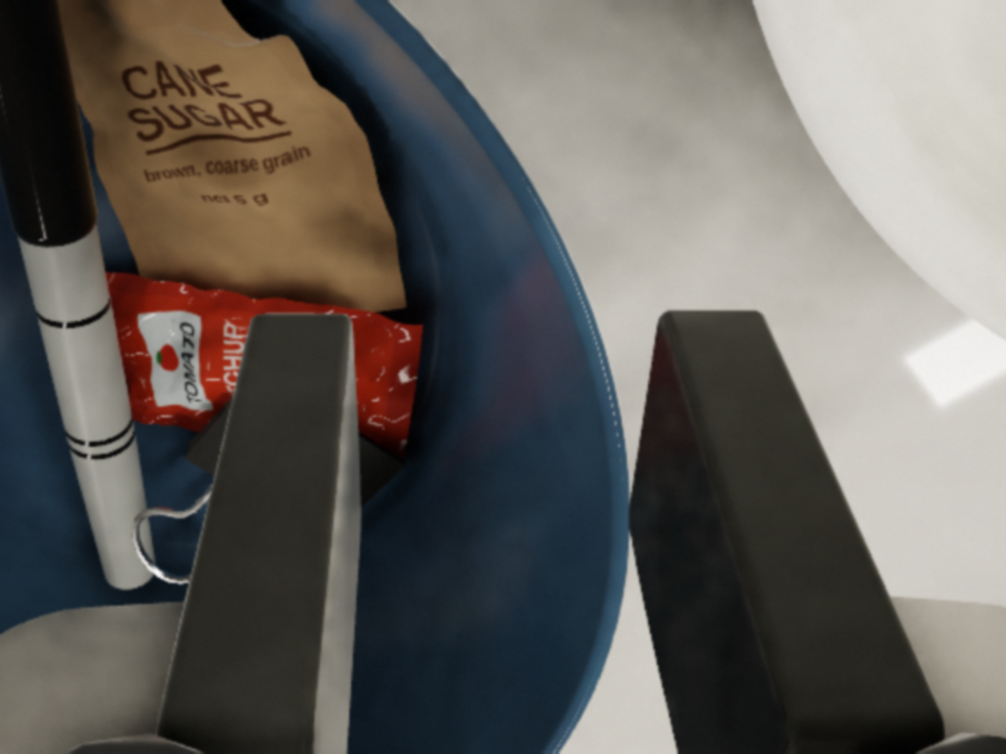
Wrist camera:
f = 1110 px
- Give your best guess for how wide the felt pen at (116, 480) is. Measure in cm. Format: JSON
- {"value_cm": 1.1}
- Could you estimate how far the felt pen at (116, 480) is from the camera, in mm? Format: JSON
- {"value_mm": 198}
